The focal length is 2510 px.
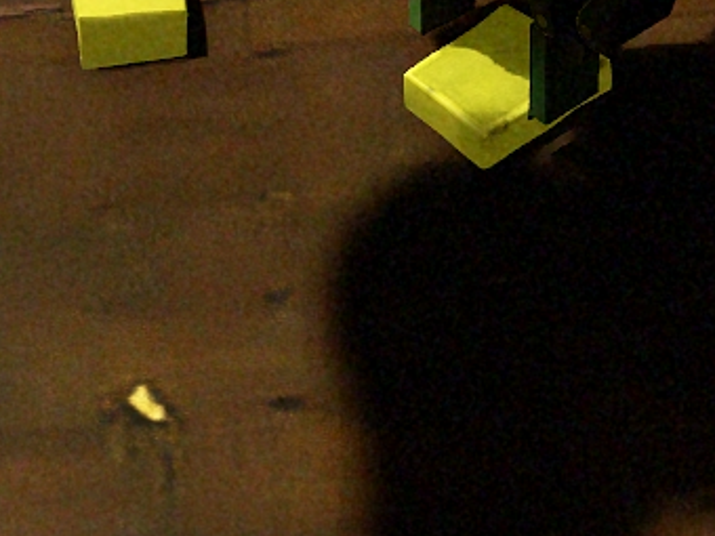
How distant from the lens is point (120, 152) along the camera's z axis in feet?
2.569

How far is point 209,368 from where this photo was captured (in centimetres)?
72.1

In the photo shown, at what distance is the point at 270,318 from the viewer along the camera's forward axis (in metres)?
0.733

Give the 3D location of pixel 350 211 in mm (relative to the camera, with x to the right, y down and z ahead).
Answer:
(-2, -17, 761)

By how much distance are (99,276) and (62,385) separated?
43mm

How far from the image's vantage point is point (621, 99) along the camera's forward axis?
790mm

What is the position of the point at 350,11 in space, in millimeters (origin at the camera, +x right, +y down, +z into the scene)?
(-2, -84, 826)

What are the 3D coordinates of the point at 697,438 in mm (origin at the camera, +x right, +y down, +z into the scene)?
(94, 47, 696)

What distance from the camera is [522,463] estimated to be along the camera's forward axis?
0.692 m

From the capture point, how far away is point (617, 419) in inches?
27.62

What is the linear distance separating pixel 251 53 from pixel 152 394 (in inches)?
5.75

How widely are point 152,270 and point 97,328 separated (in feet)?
0.089

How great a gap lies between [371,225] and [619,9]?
4.30 inches

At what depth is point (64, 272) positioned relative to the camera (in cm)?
74.8

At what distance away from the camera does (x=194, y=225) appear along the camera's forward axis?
29.91 inches

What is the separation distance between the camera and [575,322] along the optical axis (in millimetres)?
727
